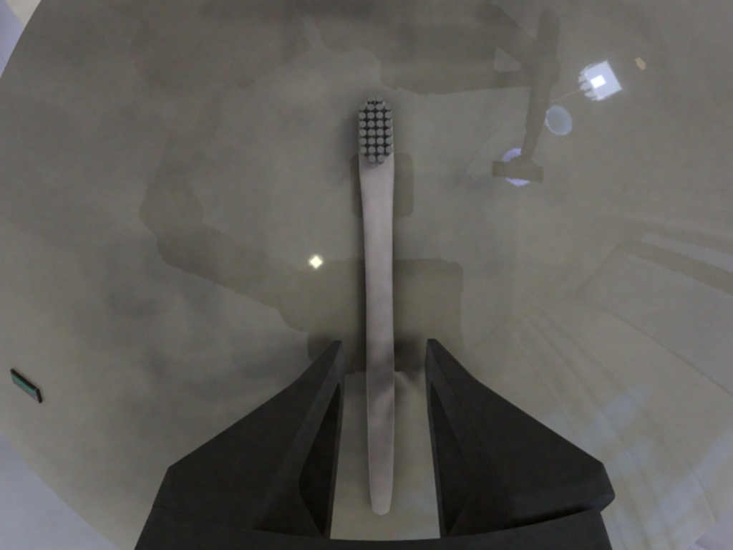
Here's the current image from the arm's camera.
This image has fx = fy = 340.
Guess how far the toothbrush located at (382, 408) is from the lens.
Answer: ~11.7 centimeters
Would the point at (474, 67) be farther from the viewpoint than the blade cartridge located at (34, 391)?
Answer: no
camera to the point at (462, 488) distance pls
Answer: ~8.2 centimeters
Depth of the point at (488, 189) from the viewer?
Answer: ~10.6 centimeters
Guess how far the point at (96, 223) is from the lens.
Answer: ~11.5 centimeters
